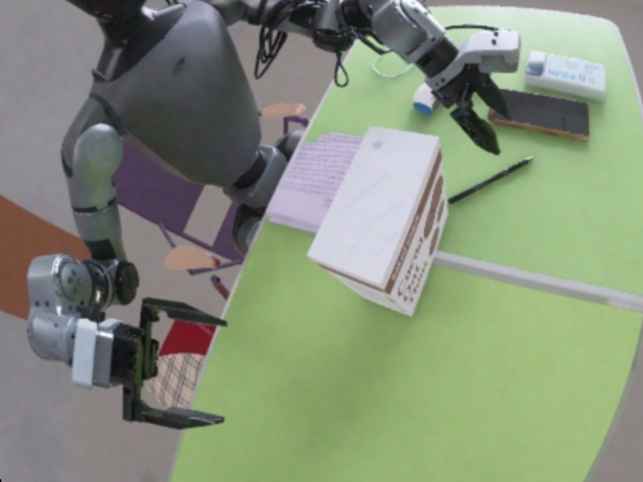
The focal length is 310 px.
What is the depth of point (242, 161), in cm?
50.4
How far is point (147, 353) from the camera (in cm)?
21.4
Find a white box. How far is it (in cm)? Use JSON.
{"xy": [369, 232], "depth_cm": 24.1}
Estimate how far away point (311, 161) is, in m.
0.54
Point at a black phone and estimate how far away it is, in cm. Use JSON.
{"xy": [532, 110], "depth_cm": 40.0}
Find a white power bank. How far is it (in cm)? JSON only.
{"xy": [554, 70], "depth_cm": 39.3}
